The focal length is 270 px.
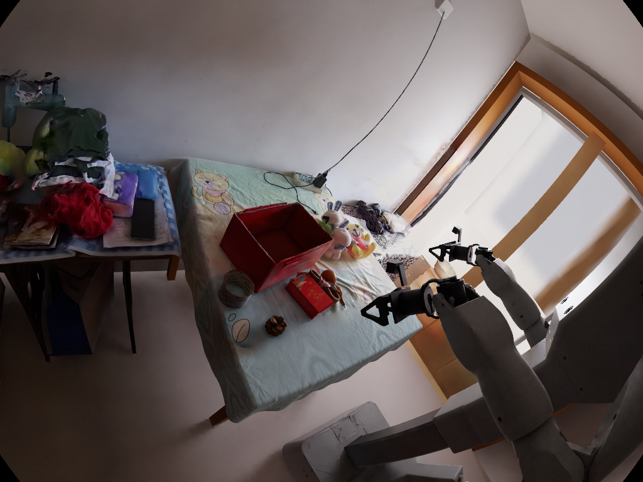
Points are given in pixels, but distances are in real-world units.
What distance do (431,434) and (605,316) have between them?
2.035ft

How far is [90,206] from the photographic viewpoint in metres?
0.463

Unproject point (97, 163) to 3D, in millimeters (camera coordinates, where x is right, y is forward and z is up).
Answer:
(-602, 513, 208)

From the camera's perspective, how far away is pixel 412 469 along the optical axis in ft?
2.364

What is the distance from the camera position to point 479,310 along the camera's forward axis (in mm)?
422

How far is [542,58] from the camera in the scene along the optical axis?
1.099 m

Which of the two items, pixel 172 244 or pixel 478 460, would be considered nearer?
pixel 172 244

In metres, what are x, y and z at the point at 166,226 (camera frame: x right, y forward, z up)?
(-0.426, 0.647, 0.039)

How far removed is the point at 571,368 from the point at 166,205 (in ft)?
3.857

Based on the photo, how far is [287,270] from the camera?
71.0 centimetres

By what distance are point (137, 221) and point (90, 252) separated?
0.159 m

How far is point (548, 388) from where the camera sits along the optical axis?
0.402 meters

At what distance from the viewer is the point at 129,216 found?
588 mm

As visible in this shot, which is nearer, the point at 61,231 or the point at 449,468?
the point at 61,231

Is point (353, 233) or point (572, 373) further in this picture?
point (353, 233)

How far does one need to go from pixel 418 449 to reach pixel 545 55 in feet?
7.966

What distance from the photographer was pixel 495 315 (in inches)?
15.96
